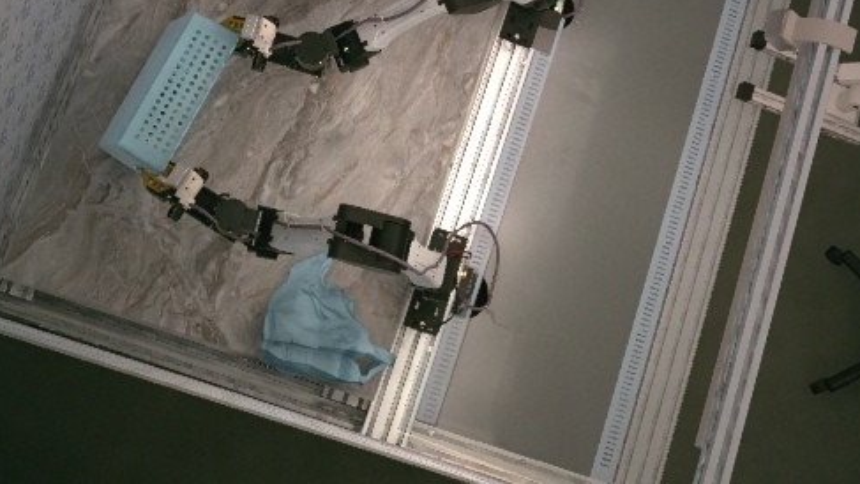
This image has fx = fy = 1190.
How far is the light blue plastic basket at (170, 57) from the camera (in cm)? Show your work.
Physical span ≈ 29.3 cm
Opposite edges: (127, 164), (211, 19)
Span in pixels = √((211 - 127)² + (164 - 19)²) = 168 px
Depth = focal length × physical span / span in pixels = 1190 × 29.3 / 168 = 207.5 cm
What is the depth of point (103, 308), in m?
2.16
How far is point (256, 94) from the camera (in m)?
2.29
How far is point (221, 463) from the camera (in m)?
2.91
